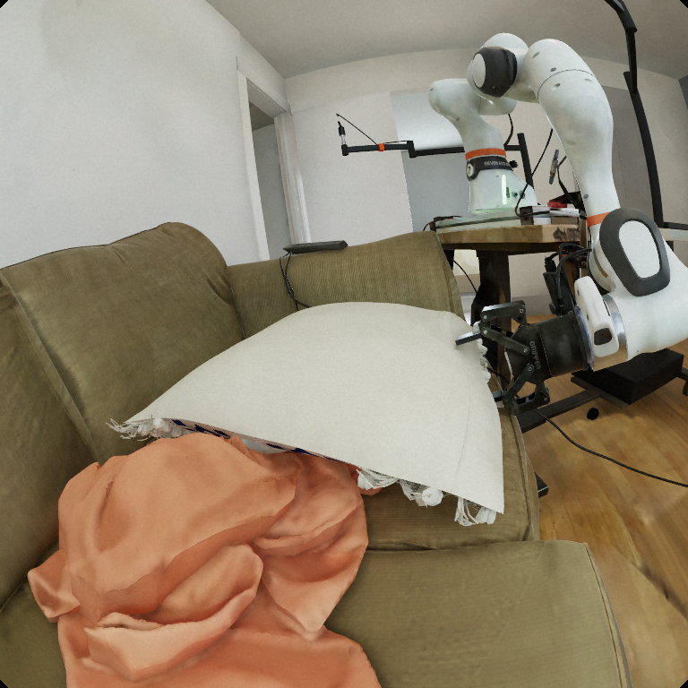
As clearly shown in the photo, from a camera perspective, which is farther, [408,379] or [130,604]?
[408,379]

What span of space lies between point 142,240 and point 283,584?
825 mm

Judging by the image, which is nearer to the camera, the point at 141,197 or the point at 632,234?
the point at 632,234

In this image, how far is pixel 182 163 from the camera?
114.1 centimetres

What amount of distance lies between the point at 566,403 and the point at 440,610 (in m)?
1.093

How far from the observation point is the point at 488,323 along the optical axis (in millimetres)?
394

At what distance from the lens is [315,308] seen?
543mm

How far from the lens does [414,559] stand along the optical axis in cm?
23.1

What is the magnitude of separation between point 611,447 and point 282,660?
1.176 meters

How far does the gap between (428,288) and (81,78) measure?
4.136ft

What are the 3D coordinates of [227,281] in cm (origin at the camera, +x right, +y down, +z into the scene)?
(-31.5, -16.9, 85.1)

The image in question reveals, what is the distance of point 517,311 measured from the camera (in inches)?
14.39

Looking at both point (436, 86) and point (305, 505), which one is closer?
point (305, 505)

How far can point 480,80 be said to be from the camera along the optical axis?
0.415 m

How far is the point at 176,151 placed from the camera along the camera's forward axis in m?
1.098

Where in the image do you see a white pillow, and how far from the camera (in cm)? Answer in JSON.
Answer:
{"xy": [327, 394], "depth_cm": 30.2}

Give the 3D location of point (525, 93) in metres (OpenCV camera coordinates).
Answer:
(0.320, -0.441, 0.403)

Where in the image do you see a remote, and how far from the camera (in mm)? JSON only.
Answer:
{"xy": [297, 247], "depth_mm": 871}

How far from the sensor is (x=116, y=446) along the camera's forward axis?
44.6cm
